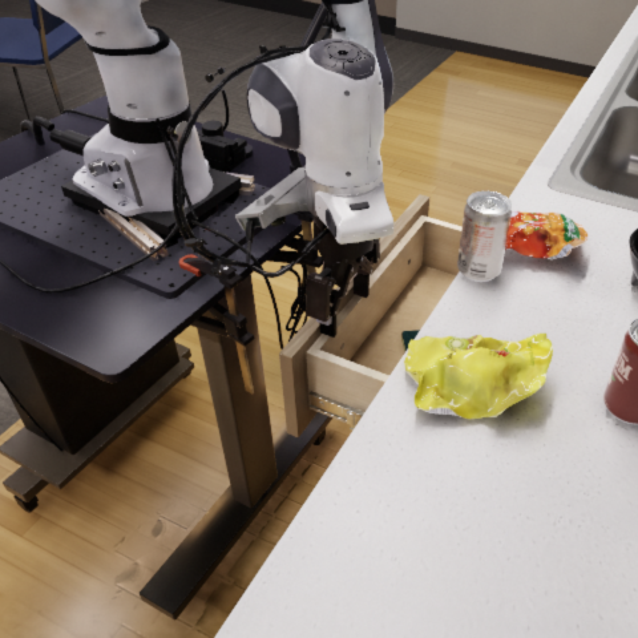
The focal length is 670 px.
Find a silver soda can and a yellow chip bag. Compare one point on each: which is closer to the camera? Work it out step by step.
Silver soda can: at (483, 223), depth ≈ 80.0 cm
Yellow chip bag: at (452, 364), depth ≈ 68.7 cm
Comparison: 68.7 < 80.0
Closer: yellow chip bag
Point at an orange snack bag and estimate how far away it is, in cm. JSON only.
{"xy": [523, 227], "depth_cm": 88.1}
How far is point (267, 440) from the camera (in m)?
1.420
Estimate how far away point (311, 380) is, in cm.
87.6
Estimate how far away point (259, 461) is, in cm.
142.1
